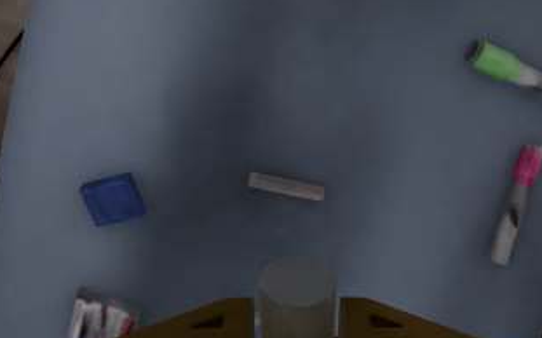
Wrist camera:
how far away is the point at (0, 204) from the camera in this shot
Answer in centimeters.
It's 37.5 centimeters away.
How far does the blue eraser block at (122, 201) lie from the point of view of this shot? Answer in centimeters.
That's 36.1 centimeters.
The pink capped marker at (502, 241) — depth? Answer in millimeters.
Maybe 413 millimeters.
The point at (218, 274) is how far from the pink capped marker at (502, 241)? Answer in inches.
I get 8.7 inches.
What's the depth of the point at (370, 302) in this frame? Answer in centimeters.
About 8.7 centimeters.
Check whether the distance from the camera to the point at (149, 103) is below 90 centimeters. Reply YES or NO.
YES
